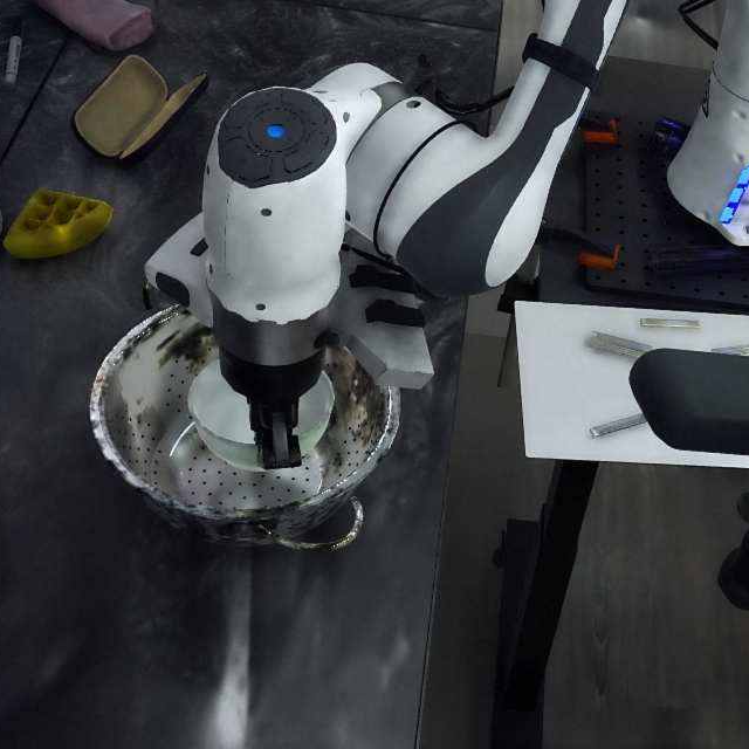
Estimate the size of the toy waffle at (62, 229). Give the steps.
Actual span ≈ 7.8 cm
Edges: (15, 220), (96, 236)
Span in pixels = √((96 - 15)² + (236 - 220)²) = 83 px
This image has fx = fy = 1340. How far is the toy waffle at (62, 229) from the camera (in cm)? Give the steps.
Distance = focal length · actual span / span in pixels = 1340 · 7.8 / 83 = 125.9 cm
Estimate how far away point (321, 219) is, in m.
0.799
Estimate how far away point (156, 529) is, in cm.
111.7
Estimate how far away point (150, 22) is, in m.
1.596
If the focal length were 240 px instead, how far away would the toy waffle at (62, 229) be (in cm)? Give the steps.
Distance = focal length · actual span / span in pixels = 240 · 7.8 / 83 = 22.6 cm
